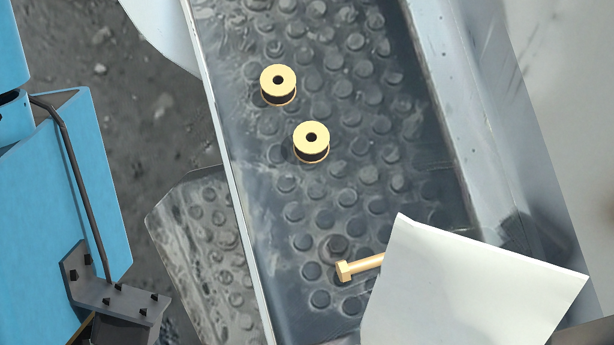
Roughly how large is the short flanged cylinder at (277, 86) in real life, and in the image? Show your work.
Physical size ≈ 3.0 cm
Opposite edges: (277, 64), (277, 106)
Apparent size = 106 - 64 = 42 px
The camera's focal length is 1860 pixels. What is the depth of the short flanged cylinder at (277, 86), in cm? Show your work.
Distance from the camera = focal length * physical size / apparent size = 1860 * 3.0 / 42 = 132.9 cm
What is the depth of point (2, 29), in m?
0.731
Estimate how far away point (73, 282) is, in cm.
75.8
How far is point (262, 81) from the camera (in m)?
1.320
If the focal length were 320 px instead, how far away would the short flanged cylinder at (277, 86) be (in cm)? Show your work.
Distance from the camera = focal length * physical size / apparent size = 320 * 3.0 / 42 = 22.9 cm
